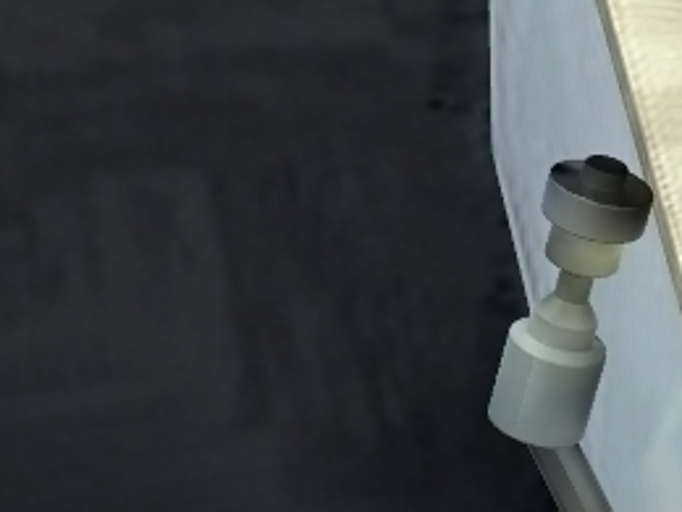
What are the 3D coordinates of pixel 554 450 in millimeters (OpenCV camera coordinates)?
(85, 77, 1397)

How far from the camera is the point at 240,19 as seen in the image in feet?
10.311

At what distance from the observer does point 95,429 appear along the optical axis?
2.851 m

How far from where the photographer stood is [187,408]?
2.861m

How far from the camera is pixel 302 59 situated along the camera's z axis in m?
3.109

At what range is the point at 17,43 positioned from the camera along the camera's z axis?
3.134 meters

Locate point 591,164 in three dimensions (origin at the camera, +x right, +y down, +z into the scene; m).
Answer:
(0.096, -0.035, 1.355)

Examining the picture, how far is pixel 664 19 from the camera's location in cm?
193.5

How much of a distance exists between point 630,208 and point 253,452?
150.3 cm

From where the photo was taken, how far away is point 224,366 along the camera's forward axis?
9.473 feet

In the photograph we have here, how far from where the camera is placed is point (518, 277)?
9.634ft

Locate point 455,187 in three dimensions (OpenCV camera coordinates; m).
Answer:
(0.097, -0.058, 3.004)

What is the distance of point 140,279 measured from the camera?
2.951 m
